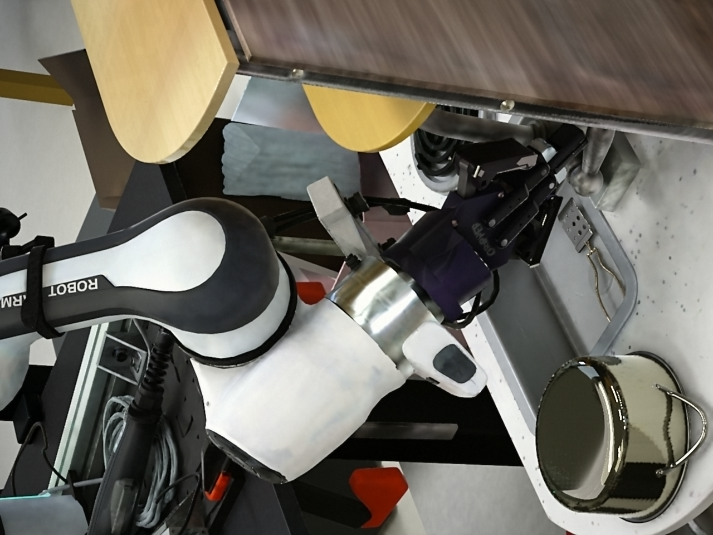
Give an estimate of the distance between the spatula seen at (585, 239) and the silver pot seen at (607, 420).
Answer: 29 cm
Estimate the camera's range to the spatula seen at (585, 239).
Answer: 167 cm
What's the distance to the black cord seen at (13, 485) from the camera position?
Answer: 212 cm
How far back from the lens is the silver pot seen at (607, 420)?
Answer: 141 cm
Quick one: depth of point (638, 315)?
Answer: 150 cm
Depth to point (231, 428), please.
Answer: 139 cm
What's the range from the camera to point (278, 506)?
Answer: 170 cm
